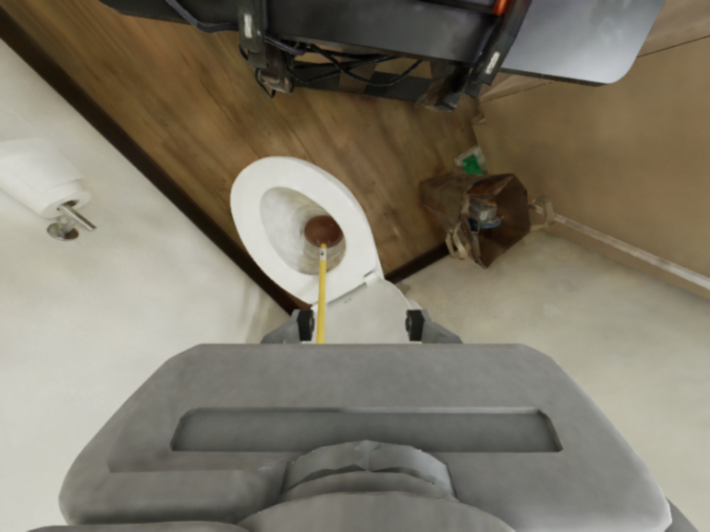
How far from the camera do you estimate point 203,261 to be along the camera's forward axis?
90.2cm

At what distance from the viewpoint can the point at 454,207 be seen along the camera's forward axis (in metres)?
0.78

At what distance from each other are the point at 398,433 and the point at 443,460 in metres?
0.02

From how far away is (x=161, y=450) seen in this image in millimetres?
78

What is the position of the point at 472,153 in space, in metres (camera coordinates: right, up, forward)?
(0.491, 0.468, 0.944)

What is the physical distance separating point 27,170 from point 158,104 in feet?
1.82

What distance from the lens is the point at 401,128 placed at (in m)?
0.94

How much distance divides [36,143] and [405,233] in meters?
1.17

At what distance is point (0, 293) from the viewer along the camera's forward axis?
434mm

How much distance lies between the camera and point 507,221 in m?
0.87

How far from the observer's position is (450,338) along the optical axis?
0.14m

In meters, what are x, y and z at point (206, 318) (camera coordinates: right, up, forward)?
(-0.514, -0.181, 0.785)

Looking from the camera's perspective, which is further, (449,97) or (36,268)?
(36,268)

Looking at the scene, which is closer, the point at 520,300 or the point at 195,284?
the point at 520,300

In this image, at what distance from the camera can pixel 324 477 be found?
6.3 centimetres

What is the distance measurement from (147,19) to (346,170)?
0.79 meters

